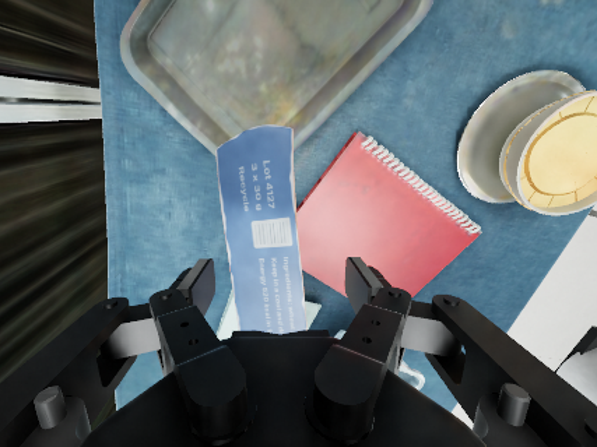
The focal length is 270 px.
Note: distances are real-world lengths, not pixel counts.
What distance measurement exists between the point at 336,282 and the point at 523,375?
0.980 feet

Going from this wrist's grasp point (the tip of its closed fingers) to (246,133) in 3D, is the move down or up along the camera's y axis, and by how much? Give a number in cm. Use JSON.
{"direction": "up", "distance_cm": 7.3}

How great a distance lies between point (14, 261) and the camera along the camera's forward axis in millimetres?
312

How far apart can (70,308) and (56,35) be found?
1.340 ft

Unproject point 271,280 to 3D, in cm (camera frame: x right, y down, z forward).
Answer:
(-1.6, 3.2, 15.1)

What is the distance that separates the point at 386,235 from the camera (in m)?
0.346

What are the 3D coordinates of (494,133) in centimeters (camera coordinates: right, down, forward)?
(21.8, -10.2, 32.0)

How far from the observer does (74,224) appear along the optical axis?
407 millimetres

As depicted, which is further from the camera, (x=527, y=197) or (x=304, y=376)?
(x=527, y=197)

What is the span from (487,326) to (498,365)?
0.060 ft

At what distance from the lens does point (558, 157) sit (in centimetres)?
29.4

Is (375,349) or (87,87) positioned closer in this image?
(375,349)

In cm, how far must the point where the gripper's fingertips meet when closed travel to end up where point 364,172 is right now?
20.1

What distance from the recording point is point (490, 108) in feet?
1.011

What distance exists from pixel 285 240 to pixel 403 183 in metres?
0.225

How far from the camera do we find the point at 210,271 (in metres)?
0.138

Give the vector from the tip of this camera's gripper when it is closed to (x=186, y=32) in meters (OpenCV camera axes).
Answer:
(-0.097, -0.211, 0.096)

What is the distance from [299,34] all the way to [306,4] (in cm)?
2.4

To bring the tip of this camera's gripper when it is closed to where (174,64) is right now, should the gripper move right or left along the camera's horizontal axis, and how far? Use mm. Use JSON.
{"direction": "left", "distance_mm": 114}

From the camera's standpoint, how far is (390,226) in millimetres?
343

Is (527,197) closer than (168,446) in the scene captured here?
No

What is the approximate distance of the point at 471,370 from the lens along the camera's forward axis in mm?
83

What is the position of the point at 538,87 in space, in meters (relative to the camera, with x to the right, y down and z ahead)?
(0.252, -0.144, 0.304)

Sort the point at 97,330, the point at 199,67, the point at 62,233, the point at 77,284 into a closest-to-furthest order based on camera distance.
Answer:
the point at 97,330 < the point at 199,67 < the point at 62,233 < the point at 77,284

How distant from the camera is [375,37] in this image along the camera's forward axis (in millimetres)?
266

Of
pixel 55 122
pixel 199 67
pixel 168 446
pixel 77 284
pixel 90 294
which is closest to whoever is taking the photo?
pixel 168 446

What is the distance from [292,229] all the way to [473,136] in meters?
0.283
